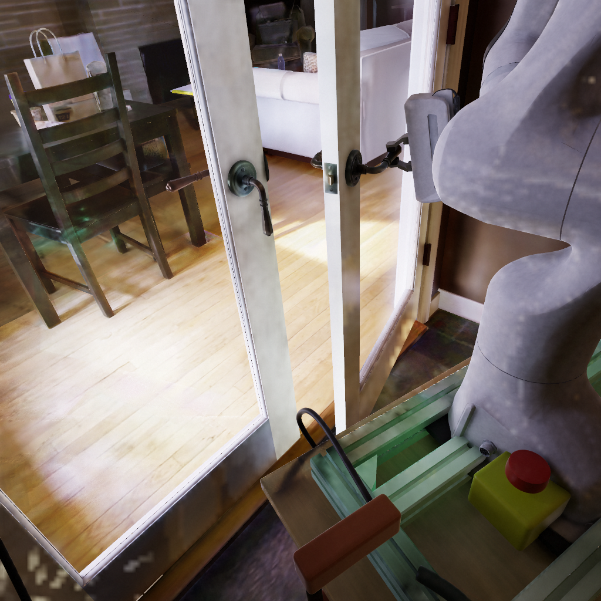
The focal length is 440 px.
Q: How far into the scene is the spot at (520, 476), counting from the camera?
A: 42.7 cm.
Q: How far from the camera would you say the spot at (567, 463) is?
A: 43.8 cm.
Q: If you measured from the camera, would the spot at (477, 273) or the spot at (340, 507) be closer?
A: The spot at (340, 507).
Q: Estimate, in the real 3D scene, the distance from the spot at (340, 507) to the spot at (520, 476).
A: 18.9 cm.
Q: Is it the spot at (554, 188) or the spot at (435, 82) that's closer to the camera?
A: The spot at (554, 188).
Q: Determine whether the spot at (411, 533) is located at a distance greater than 80 cm from the camera.
A: No.
